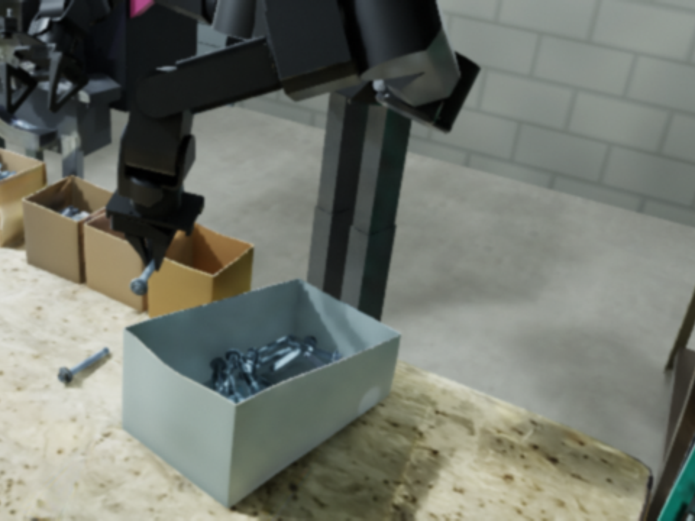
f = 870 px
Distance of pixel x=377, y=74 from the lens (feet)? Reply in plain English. In this image, the depth of pixel x=377, y=74 is roughly 3.0 ft.
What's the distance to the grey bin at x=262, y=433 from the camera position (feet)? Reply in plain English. From the viewpoint of this photo, the grey bin at x=262, y=433 is 3.1 ft away.
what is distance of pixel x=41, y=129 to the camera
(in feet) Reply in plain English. The photo places pixel x=41, y=129 at a depth of 6.4 ft.
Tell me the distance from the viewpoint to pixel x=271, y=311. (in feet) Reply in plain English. The distance between the lens and pixel x=271, y=311 is 3.9 ft.
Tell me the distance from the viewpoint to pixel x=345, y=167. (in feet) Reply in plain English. From the lens, pixel x=345, y=167 is about 5.2 ft away.
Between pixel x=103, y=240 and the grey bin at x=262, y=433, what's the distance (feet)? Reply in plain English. A string stretched from pixel x=103, y=240 to the grey bin at x=262, y=433 would measure 1.4 ft.
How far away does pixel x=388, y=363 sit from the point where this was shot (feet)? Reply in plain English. The camera sees pixel x=388, y=363 at a depth of 3.6 ft.
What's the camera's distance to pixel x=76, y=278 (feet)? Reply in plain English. Relative to the camera, pixel x=76, y=278 sits at a depth of 4.2 ft.
